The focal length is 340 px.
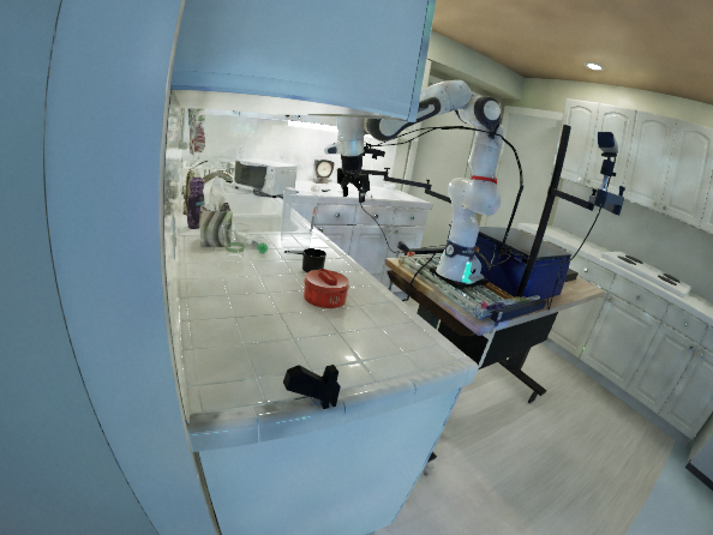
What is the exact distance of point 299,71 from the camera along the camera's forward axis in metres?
0.34

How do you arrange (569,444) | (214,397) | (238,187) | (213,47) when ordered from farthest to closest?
1. (238,187)
2. (569,444)
3. (214,397)
4. (213,47)

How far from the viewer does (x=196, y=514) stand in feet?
1.56

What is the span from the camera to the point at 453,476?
139.5 centimetres

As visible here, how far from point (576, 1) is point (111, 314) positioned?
2313 mm

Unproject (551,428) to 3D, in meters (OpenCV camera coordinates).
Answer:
(1.199, 0.995, 1.727)

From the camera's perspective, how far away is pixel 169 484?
1.375 ft

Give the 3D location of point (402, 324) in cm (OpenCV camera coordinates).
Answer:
(12.0, 14.8, 88.3)

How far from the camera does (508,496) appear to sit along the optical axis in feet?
4.21

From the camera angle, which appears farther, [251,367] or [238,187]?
[238,187]

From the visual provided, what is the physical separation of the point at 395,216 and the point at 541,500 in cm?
217.6

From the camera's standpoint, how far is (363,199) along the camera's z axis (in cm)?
115.5

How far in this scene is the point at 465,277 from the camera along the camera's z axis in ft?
4.32

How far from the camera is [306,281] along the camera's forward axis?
90.4 centimetres

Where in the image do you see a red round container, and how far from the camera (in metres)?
(323, 287), 0.876 metres

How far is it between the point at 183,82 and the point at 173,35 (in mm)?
68

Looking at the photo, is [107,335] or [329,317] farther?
[329,317]

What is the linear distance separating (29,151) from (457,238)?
127.4cm
